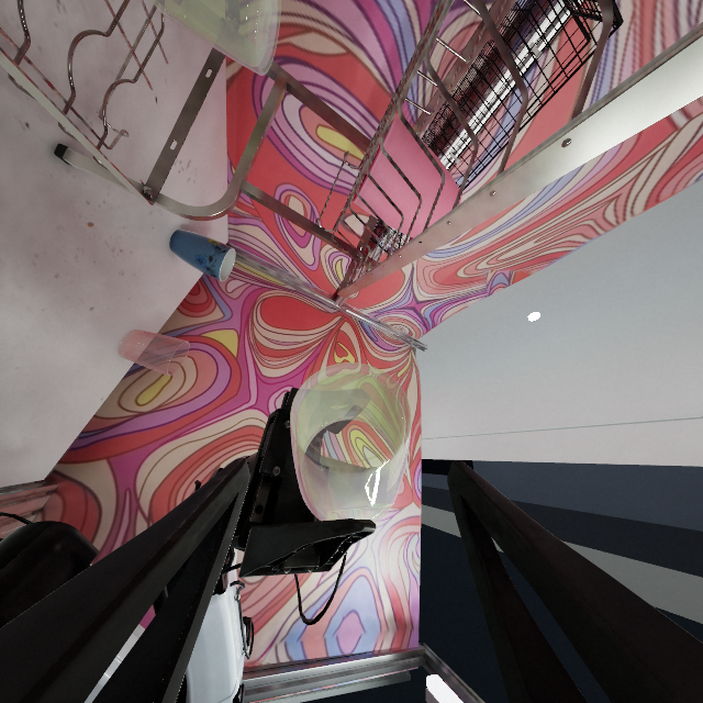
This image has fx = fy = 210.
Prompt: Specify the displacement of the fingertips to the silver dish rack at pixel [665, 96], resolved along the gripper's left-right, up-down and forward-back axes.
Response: right: 7.6 cm, up: 12.4 cm and forward: 0.5 cm

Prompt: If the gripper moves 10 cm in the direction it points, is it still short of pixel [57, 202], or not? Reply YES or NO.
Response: YES

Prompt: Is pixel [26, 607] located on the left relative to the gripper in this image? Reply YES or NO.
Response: YES

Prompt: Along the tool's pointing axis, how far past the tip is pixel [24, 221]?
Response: about 18.0 cm

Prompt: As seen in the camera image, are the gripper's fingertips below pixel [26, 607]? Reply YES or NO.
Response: NO

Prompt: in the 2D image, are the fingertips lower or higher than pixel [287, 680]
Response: higher

